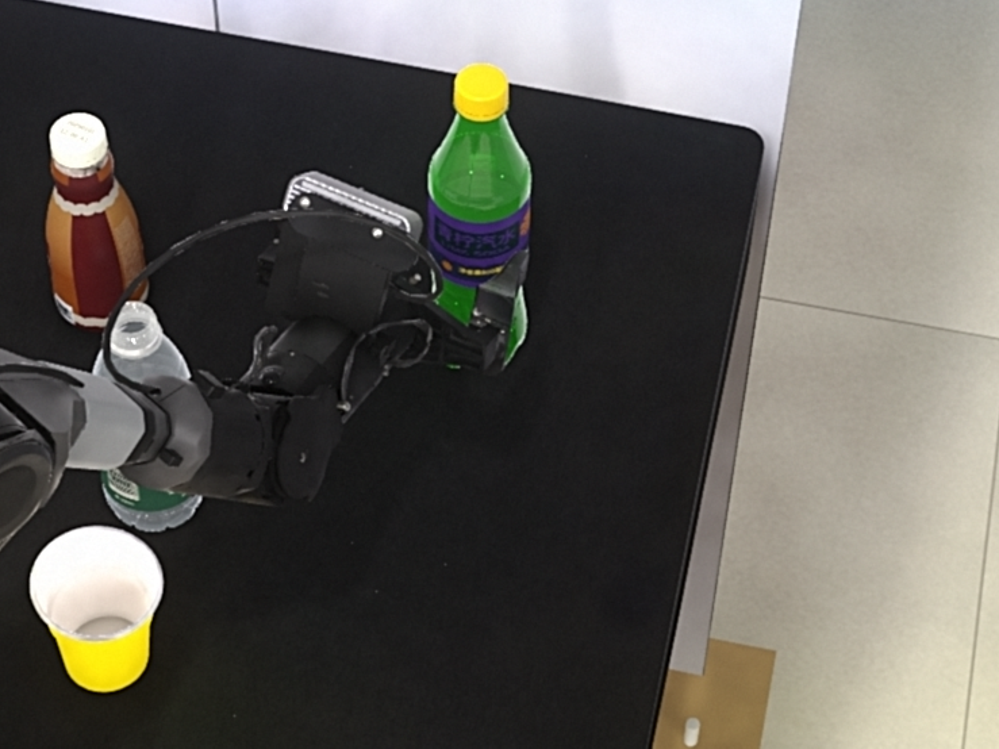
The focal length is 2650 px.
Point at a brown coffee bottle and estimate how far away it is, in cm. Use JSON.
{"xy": [104, 219], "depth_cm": 163.3}
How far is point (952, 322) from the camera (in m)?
2.677
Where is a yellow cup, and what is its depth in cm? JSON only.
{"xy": [81, 606], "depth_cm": 154.6}
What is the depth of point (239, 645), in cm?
155.4
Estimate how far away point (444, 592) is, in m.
1.579
